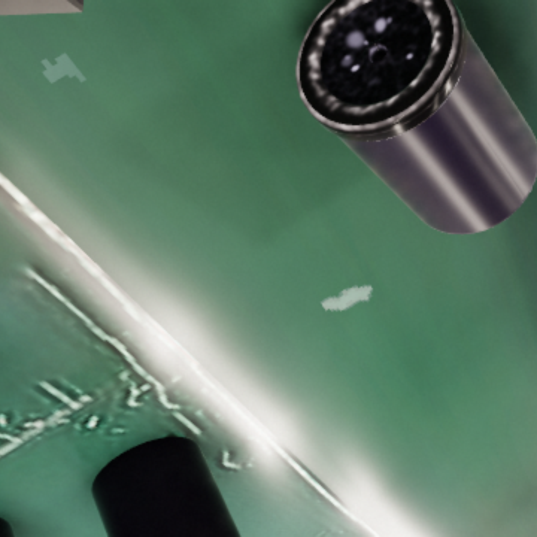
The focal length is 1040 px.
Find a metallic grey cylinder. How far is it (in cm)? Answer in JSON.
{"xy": [449, 134], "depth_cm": 36.8}
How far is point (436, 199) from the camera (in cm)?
40.3
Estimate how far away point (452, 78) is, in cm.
35.0
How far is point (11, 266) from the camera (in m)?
0.400
